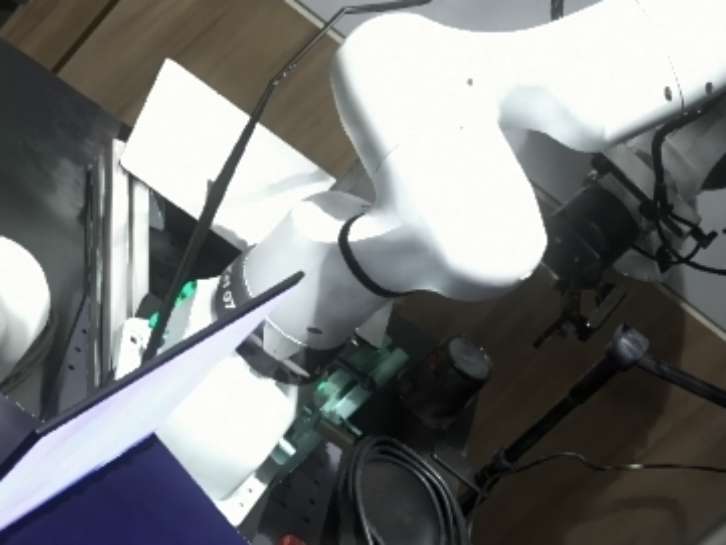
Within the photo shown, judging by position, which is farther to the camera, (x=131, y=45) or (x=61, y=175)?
(x=131, y=45)

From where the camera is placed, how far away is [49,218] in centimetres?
269.5

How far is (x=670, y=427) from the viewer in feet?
11.059

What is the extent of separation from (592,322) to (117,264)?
485 millimetres

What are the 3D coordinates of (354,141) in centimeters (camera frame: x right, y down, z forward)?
(-0.7, -10.5, 240.3)

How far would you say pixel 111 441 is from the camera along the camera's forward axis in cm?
224.8

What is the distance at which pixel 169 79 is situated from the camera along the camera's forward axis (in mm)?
2846

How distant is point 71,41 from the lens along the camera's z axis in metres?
3.242

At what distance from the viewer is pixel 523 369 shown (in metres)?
3.368

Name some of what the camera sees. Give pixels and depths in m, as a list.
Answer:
- metal cup (453,360): 2.811 m

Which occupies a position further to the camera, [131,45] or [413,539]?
[131,45]

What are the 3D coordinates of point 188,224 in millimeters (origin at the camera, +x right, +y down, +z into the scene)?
(-165, -46, 2814)

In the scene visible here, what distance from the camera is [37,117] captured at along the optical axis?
2.774 m

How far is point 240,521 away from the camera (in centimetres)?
249.6

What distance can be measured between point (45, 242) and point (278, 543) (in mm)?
371

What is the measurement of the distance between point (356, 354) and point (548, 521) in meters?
0.792

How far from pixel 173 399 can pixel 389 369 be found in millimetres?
503
